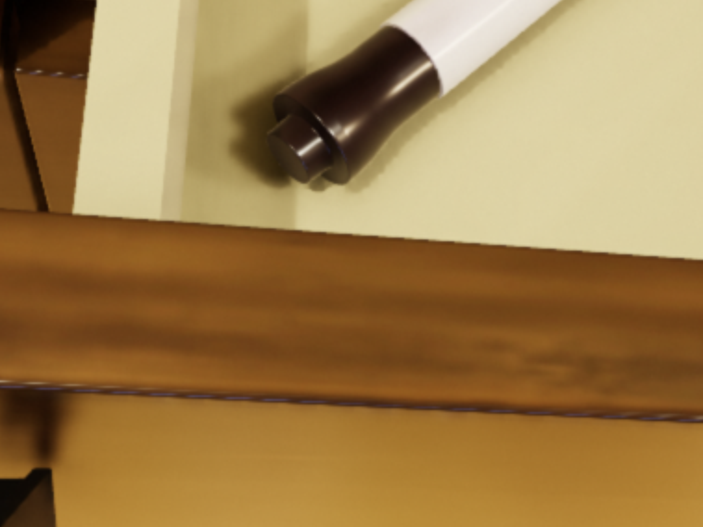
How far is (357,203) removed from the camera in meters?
0.26

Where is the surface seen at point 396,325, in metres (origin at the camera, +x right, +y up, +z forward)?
(0.004, -0.006, 0.133)

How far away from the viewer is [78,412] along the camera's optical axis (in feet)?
0.45

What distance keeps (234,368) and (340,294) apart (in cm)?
1.2

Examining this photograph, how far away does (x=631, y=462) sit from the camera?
152 mm

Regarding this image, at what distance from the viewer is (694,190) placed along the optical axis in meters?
0.26

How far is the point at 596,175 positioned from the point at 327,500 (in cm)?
10.6

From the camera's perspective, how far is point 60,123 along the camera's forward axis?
0.29m

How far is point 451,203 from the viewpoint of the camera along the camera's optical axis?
0.843 feet

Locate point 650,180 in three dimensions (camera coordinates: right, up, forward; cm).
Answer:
(5.5, 1.5, 26.2)

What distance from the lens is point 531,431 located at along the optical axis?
139 millimetres

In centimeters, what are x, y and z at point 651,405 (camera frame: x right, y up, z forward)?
(2.8, -1.3, 13.3)

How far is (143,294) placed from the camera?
13.2 cm

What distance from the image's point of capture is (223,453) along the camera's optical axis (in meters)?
0.15
